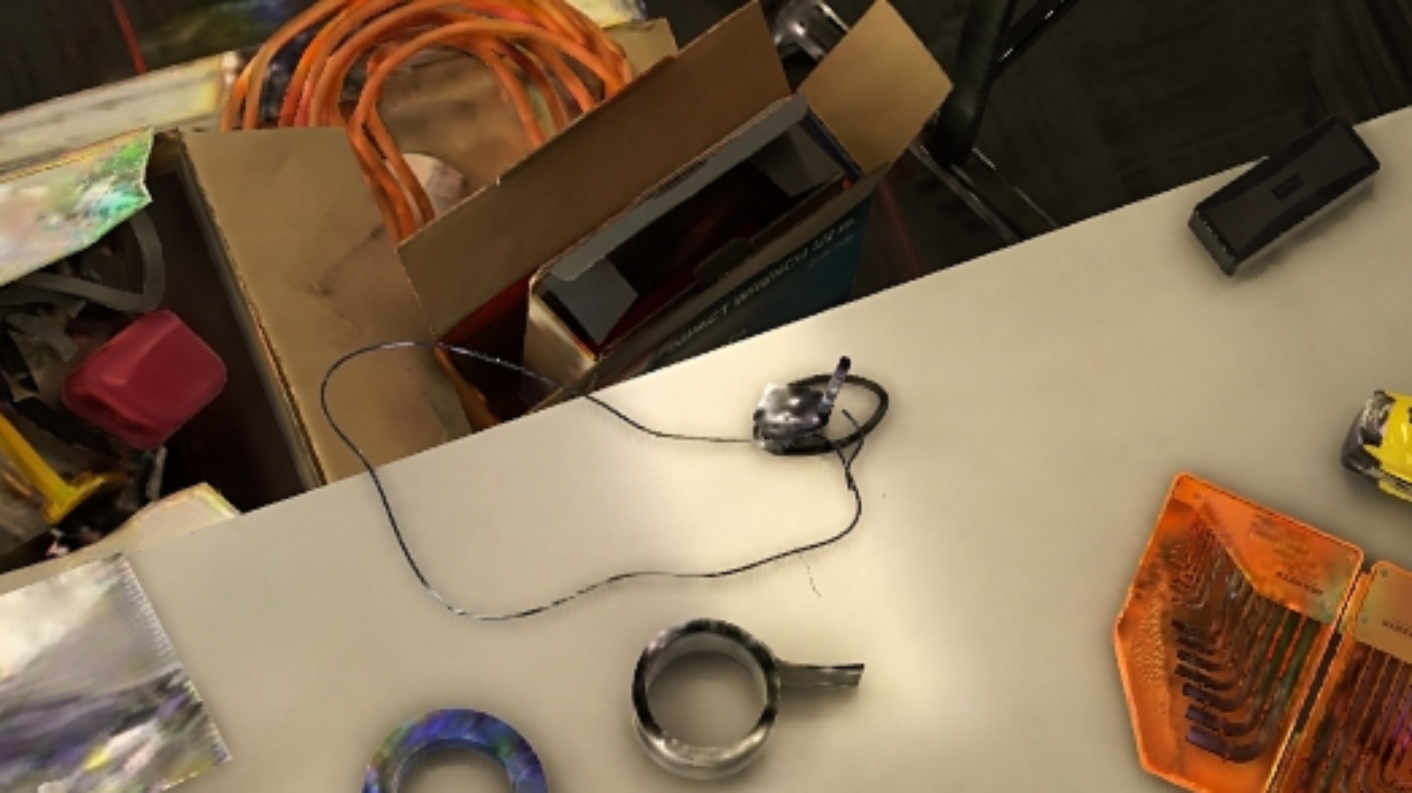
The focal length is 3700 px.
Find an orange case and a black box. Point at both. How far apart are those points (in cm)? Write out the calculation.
Orange case: pixel (1189, 621), depth ≈ 233.7 cm
Black box: pixel (1318, 173), depth ≈ 241.1 cm
Difference in the image plane ≈ 30.5 cm
Depth difference = 241.1 - 233.7 = 7.4 cm
Total distance = √(difference in the image plane² + depth difference²) = √(30.5² + 7.4²) = 31.4 cm
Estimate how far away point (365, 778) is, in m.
2.255
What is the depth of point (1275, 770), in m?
2.313
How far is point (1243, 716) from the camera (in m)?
2.337
